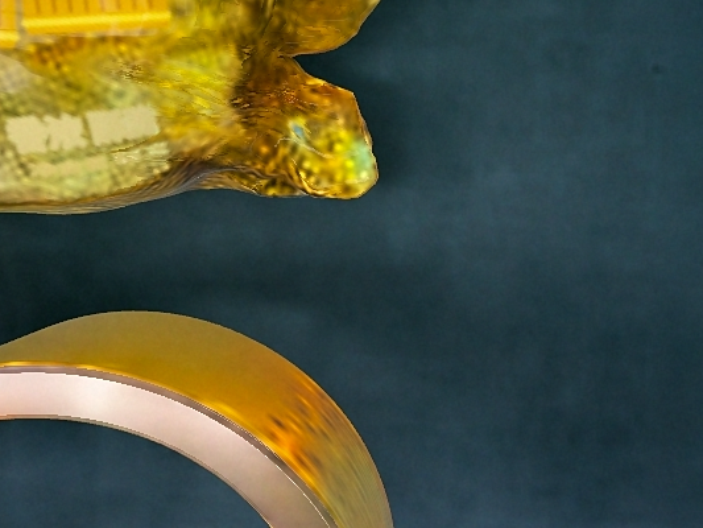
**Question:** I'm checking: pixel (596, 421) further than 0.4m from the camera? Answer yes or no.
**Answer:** no

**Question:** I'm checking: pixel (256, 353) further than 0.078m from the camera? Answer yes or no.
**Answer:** yes

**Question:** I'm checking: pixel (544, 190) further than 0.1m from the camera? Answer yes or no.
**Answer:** yes

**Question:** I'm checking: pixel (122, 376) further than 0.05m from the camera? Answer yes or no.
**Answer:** yes

